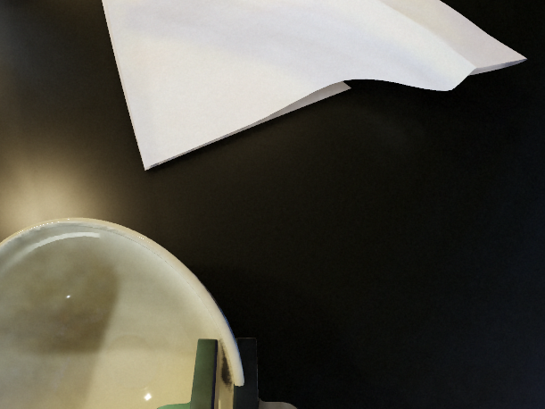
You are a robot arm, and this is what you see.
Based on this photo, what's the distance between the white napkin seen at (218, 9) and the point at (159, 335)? 17.0 centimeters
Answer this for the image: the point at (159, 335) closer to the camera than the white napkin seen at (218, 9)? Yes
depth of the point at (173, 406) 9.8 centimeters
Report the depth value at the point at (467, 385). 16.2 centimeters
